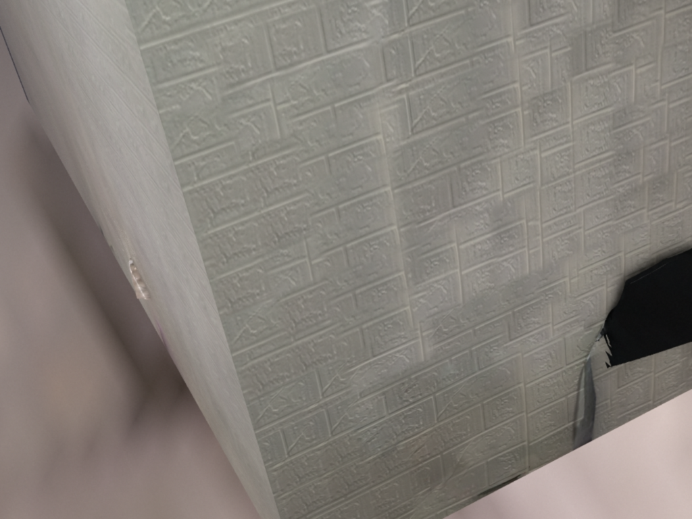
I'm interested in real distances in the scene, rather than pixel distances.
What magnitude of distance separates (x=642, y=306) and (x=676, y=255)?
0.125m

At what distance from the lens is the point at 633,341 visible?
1.987 m

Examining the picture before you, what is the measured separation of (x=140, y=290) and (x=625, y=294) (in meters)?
1.238

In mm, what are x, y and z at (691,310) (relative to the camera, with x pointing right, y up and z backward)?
(736, -109, -2022)

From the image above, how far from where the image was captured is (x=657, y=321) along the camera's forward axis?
78.23 inches

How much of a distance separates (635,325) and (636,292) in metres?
0.091

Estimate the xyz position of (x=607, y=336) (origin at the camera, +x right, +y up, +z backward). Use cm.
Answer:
(53.6, -15.7, -194.5)

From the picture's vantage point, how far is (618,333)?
194.9 centimetres

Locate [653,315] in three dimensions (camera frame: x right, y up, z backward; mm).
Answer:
(639, -116, -1971)

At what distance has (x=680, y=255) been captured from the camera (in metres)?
1.907

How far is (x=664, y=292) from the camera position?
194.7cm

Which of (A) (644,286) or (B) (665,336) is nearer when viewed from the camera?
(A) (644,286)

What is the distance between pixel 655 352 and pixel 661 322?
8.2 centimetres

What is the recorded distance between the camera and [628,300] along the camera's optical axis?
6.254 feet

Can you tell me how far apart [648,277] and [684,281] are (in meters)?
0.111

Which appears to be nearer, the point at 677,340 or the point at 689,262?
the point at 689,262

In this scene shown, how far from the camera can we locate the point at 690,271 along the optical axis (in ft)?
6.395

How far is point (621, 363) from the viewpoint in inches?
79.03

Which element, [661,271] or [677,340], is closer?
[661,271]

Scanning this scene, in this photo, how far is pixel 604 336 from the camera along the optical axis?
194.0 centimetres

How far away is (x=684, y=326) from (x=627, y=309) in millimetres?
204
